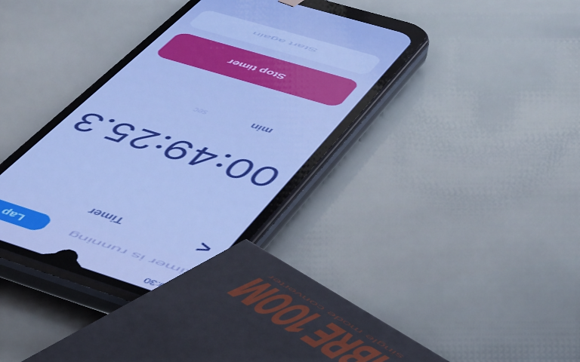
Measured from the camera, the farther of point (334, 186) and point (196, 321) is point (334, 186).
Measured from the camera, point (550, 191) is 20.0 inches away.
For point (226, 36) versus point (301, 250), the deeper object is point (226, 36).
The 3D distance between point (196, 321) and point (411, 187) comes to 4.6 inches.
The actual distance between point (301, 250) and point (334, 186) is close to 1.3 inches.
The estimated depth of point (548, 156) from the camera is 20.6 inches.
The actual distance between point (226, 36) and point (550, 191) is close to 4.3 inches.
